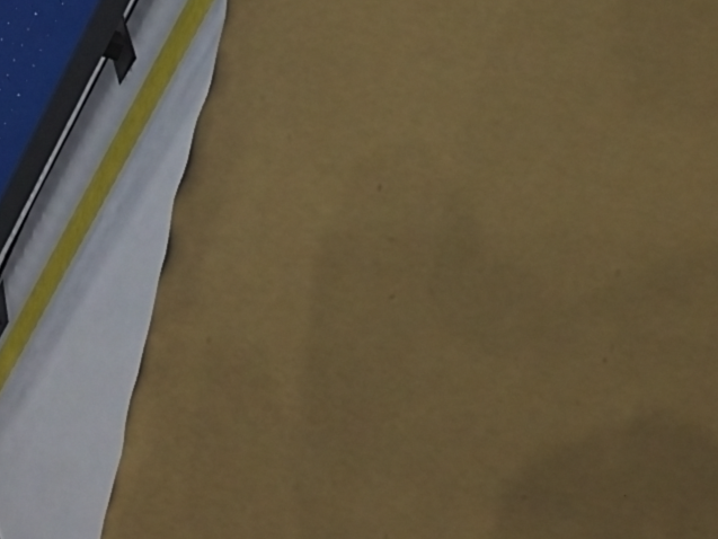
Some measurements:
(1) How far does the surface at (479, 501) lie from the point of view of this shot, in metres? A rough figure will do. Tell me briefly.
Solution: The surface at (479, 501) lies at roughly 0.20 m from the camera.
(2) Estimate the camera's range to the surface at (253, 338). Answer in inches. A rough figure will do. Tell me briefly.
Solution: The depth of the surface at (253, 338) is 8 in.
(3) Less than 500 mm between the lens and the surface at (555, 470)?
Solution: yes
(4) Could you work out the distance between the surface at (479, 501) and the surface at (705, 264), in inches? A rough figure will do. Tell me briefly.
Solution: From the surface at (479, 501) to the surface at (705, 264) it is 2 in.
